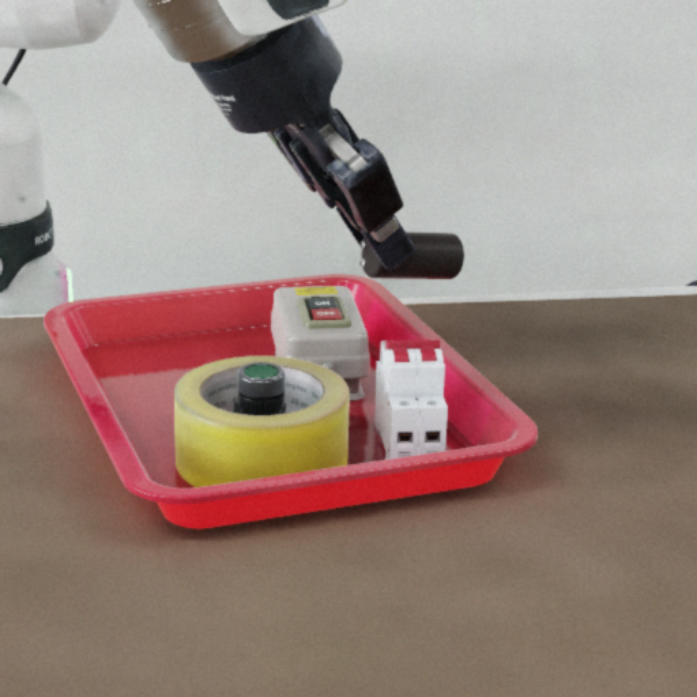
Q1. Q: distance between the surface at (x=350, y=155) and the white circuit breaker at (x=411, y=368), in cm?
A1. 17.5cm.

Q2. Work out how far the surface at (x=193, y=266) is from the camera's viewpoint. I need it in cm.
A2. 183.5cm.

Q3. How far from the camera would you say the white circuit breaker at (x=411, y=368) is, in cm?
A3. 97.7cm.

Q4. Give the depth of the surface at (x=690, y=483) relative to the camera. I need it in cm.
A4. 99.0cm.

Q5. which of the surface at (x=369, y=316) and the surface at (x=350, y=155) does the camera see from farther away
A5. The surface at (x=369, y=316).

